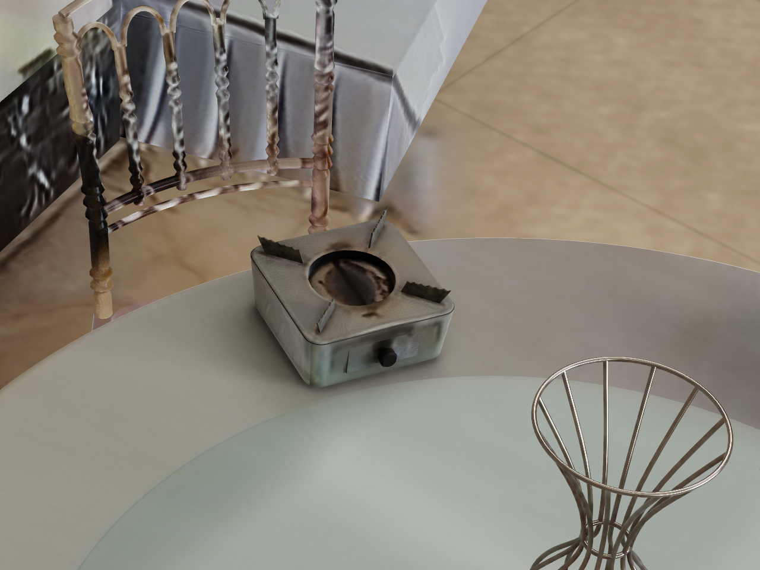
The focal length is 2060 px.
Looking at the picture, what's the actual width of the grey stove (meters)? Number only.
0.19

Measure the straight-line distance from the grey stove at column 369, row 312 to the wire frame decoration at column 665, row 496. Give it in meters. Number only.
0.72

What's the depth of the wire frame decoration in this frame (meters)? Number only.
1.51

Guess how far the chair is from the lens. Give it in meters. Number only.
2.63

